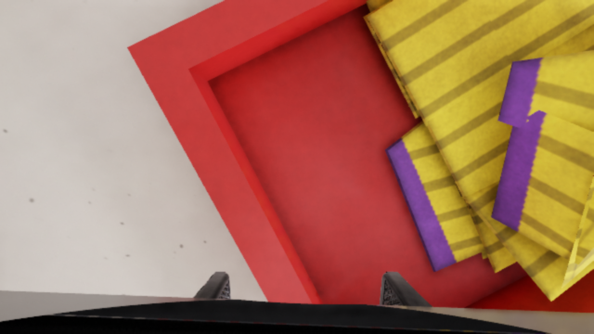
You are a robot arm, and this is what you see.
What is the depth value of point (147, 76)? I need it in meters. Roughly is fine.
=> 0.17 metres or so.
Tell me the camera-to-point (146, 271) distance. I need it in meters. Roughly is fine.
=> 0.25 metres, roughly.
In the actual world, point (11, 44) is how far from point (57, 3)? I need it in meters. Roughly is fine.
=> roughly 0.04 metres
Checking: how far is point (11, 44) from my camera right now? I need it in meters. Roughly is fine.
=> About 0.22 metres.
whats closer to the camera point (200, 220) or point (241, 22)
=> Looks like point (241, 22).
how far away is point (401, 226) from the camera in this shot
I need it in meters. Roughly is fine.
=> It's 0.26 metres away.
